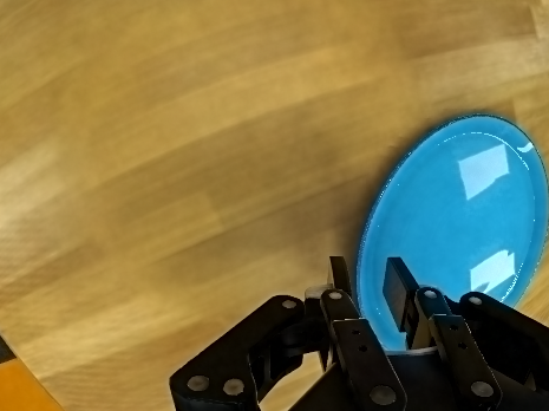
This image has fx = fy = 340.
Q: Give the depth of the spot at pixel x=361, y=274 relative to the camera.
A: 6 cm B: 18 cm C: 10 cm
A: B
Q: Need depth of the spot at pixel x=196, y=385 from the camera.
A: 11 cm B: 8 cm
A: B
Q: Please report the distance between the lens and the spot at pixel x=439, y=294.
A: 24 cm B: 12 cm C: 49 cm D: 6 cm
A: B
